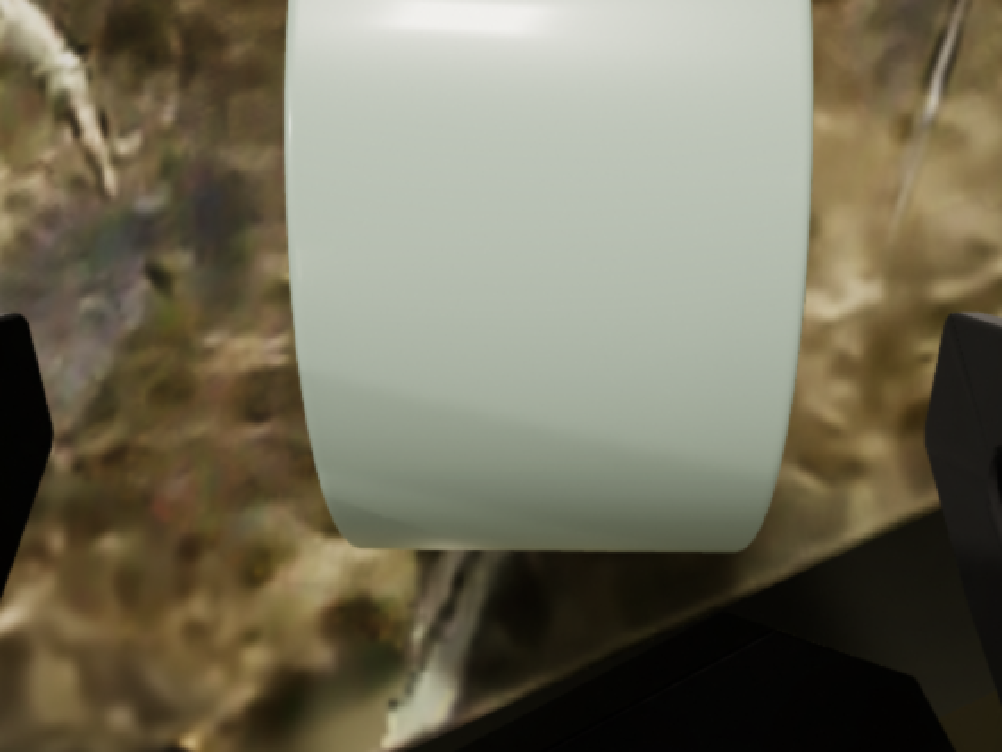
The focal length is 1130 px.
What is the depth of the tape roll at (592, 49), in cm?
10.3
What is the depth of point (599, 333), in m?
0.106
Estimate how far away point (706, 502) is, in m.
0.120
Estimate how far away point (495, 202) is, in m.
0.102
